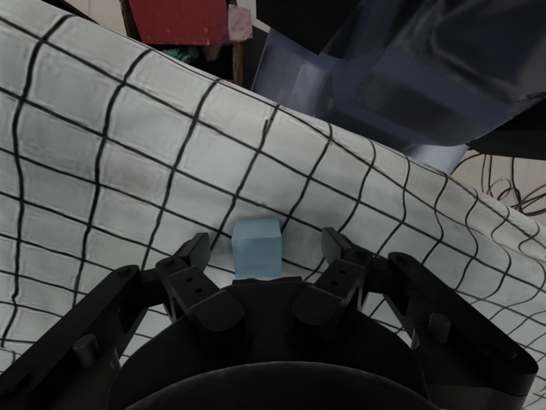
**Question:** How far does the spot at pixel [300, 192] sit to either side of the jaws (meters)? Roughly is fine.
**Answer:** right 0.03 m

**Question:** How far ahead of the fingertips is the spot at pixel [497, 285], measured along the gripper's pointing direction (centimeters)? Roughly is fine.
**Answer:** 2 cm

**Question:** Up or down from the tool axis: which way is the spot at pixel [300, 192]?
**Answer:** up

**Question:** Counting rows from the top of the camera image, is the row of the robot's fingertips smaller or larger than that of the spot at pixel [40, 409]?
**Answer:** smaller

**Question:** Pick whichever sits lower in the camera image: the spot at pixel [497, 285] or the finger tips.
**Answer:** the spot at pixel [497, 285]

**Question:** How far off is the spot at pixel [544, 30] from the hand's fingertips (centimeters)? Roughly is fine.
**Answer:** 32 cm

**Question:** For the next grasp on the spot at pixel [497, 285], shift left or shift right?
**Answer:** right

